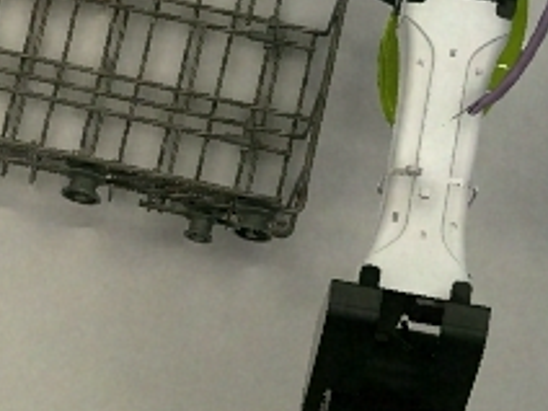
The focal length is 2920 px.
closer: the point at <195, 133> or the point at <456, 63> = point at <456, 63>
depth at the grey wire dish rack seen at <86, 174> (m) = 2.03
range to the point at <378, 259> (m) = 1.64
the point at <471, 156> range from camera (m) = 1.66
